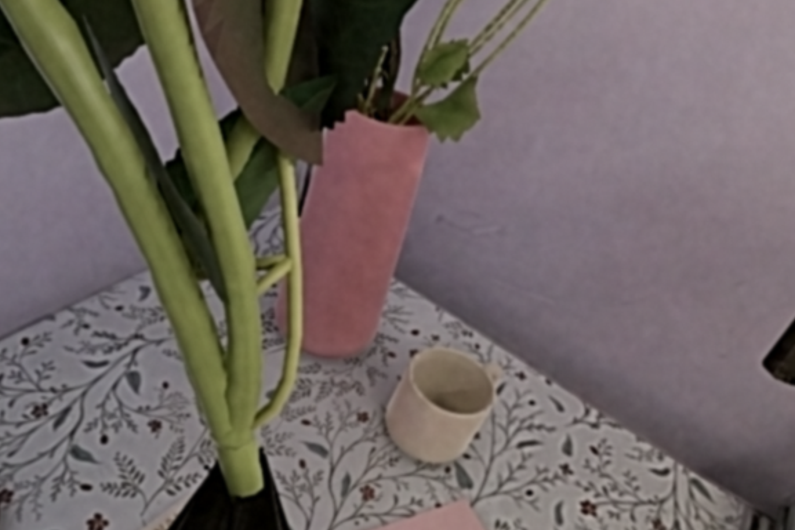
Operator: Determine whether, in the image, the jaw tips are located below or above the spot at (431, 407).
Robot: Below.
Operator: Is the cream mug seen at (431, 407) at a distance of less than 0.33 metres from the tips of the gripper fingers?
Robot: No.
